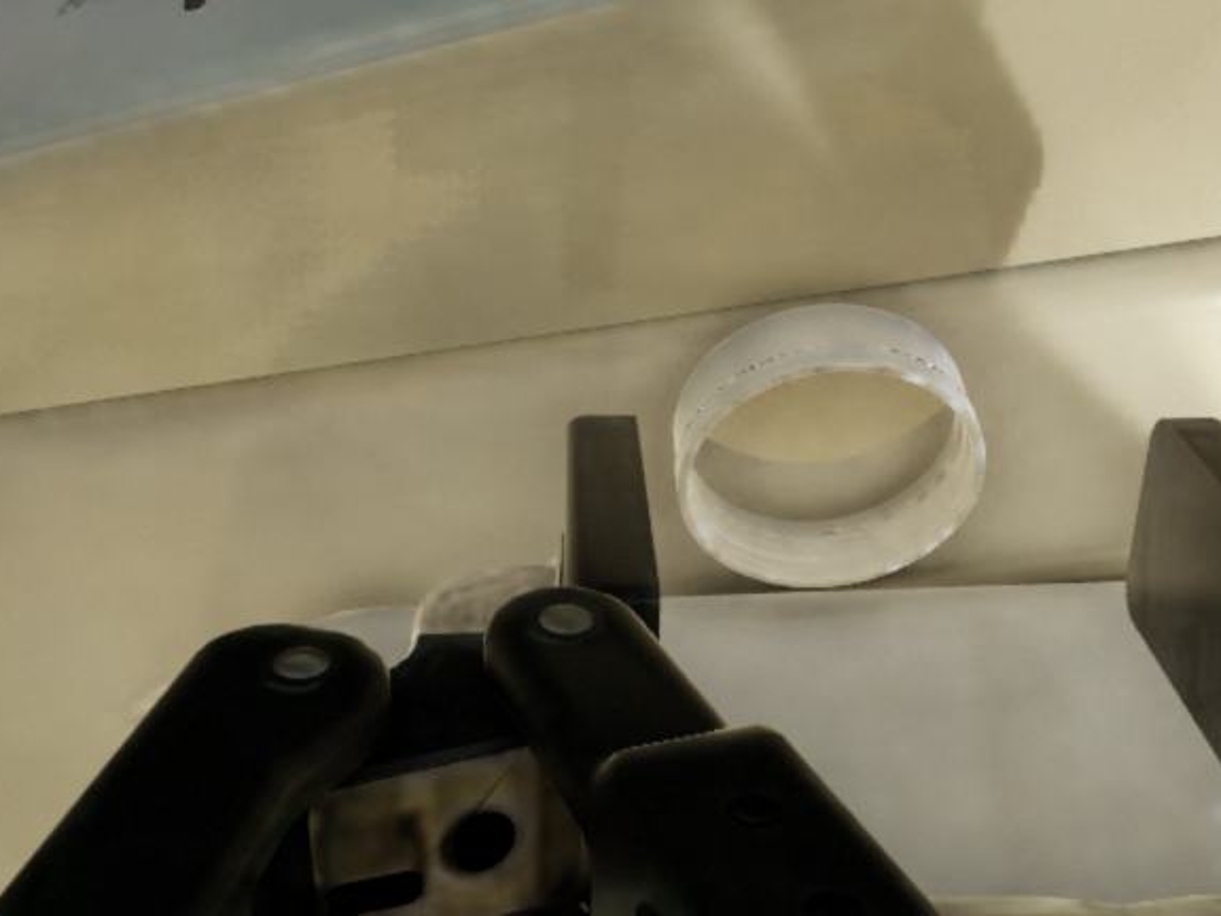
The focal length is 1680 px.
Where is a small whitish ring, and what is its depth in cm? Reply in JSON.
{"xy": [868, 386], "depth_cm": 18.7}
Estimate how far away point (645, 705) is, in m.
0.110
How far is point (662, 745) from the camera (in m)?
0.099
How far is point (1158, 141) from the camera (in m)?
0.169
